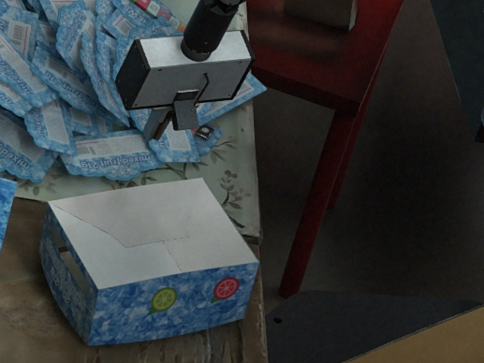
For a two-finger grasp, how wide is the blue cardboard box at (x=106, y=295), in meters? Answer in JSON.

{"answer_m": 0.25}

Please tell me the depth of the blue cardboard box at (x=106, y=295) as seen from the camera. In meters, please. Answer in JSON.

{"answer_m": 2.97}

